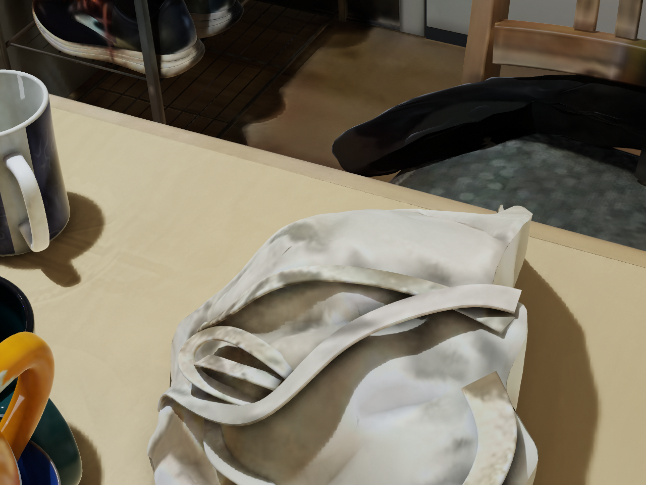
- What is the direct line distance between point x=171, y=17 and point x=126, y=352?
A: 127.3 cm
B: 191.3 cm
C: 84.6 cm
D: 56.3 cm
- A
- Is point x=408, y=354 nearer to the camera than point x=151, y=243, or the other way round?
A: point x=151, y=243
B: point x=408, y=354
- B
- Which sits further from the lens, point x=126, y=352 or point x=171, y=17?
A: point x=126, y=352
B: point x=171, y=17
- B
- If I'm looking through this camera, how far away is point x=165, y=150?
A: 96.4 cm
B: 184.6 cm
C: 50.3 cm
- A
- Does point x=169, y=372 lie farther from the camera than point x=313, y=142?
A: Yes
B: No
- B
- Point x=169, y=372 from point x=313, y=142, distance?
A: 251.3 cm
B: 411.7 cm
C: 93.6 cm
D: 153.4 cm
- D
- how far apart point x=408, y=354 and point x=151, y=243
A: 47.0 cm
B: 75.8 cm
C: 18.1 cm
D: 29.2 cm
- D
